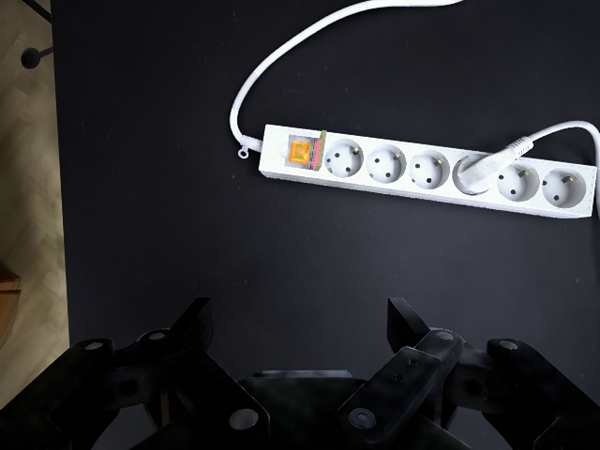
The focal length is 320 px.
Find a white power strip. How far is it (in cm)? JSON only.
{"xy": [283, 157], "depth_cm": 31.9}
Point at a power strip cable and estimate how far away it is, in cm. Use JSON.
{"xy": [394, 3], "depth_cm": 34.8}
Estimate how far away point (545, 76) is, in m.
0.342
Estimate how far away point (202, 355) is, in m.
0.091
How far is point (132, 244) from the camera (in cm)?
36.8
